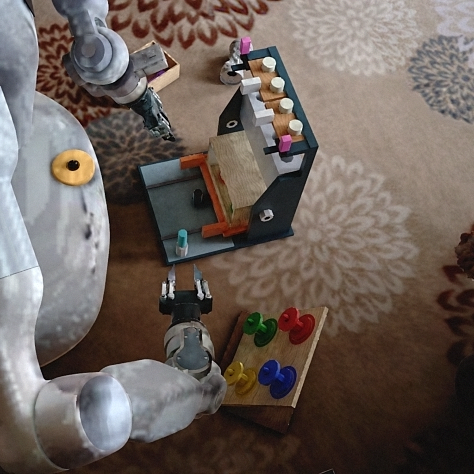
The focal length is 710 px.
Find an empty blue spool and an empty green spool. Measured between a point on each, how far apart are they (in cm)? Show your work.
Empty blue spool: at (284, 380), depth ≈ 120.9 cm
Empty green spool: at (263, 331), depth ≈ 132.9 cm
Offset across the image ≈ 7.4 cm
Depth offset = 132.9 - 120.9 = 12.0 cm
Total distance = √(offset across the image² + depth offset²) = √(7.4² + 12.0²) = 14.1 cm
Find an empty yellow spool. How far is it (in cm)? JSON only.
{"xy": [244, 382], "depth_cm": 128.3}
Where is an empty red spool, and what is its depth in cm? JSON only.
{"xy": [300, 331], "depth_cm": 125.5}
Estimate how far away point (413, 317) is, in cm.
146.4
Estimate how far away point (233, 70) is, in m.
1.304
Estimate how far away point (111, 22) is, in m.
1.742
